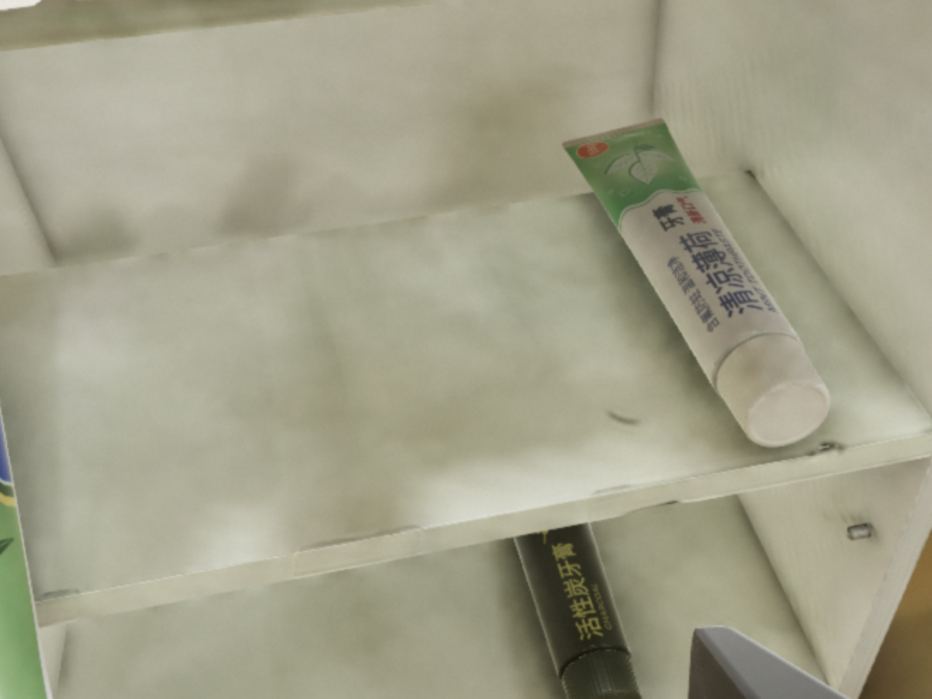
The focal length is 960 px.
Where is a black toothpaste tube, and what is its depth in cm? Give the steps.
Location: (590, 612)
Edges: (536, 610), (609, 587)
Span in the image = √((609 - 536)² + (610 - 587)²) = 77 px
Actual span ≈ 3.1 cm
Depth = focal length · actual span / span in the image = 960 · 3.1 / 77 = 38.6 cm
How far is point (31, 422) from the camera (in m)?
0.281
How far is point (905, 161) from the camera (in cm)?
26.8
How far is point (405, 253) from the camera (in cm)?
33.9
